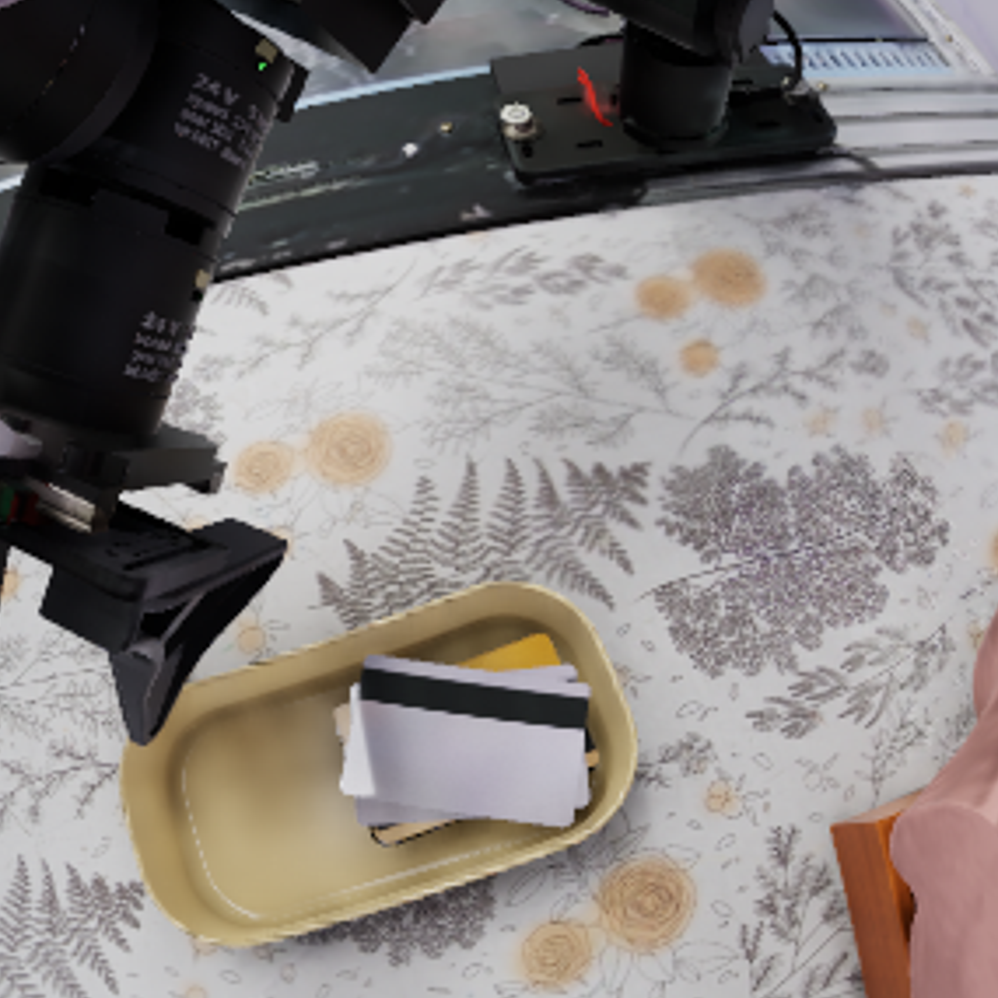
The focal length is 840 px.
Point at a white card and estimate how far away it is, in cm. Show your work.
Position in the image: (520, 775)
Opposite edges: (354, 724), (581, 756)
Span in the image = sqrt((581 - 354)^2 + (756 - 724)^2) = 229 px
Physical span: about 8.4 cm
Distance = focal length * physical span / span in the image = 840 * 8.4 / 229 = 30.8 cm
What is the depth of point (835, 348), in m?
0.384
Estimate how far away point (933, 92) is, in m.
0.463
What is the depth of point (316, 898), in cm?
30.3
